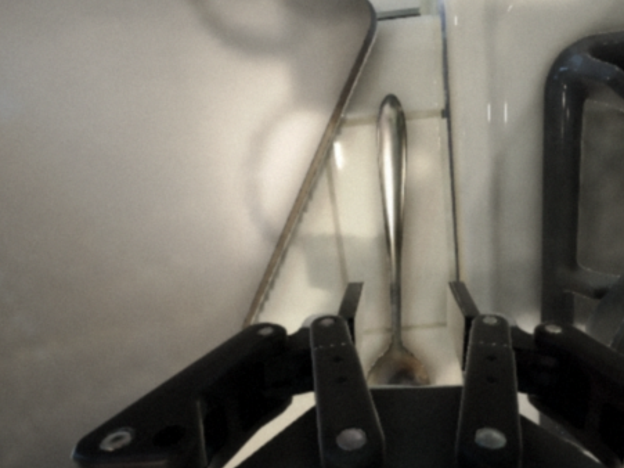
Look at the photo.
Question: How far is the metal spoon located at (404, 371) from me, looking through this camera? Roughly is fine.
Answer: 21 cm.

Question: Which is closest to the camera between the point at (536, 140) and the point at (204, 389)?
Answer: The point at (204, 389).

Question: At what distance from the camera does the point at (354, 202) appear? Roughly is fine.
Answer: 20 cm.

